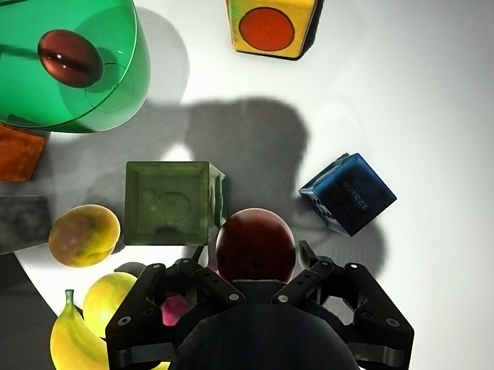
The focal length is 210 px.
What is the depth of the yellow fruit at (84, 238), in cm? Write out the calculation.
Real size ≈ 5.9 cm
Edges: (84, 205), (84, 267)
Apparent size = 267 − 205 = 62 px
Depth = focal length × real size ÷ apparent size = 210 × 5.9 ÷ 62 = 20.0 cm
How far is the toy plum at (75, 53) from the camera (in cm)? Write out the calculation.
Real size ≈ 5.2 cm
Edges: (52, 77), (89, 40)
Apparent size = √((89 − 52)² + (77 − 40)²) = 52 px
Depth = focal length × real size ÷ apparent size = 210 × 5.2 ÷ 52 = 21.0 cm
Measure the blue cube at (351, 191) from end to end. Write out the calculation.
Real size ≈ 7.5 cm
Edges: (320, 217), (375, 172)
Apparent size = √((375 − 320)² + (217 − 172)²) = 71 px
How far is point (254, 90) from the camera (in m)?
0.244
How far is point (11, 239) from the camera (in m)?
0.202
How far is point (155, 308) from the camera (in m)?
0.105
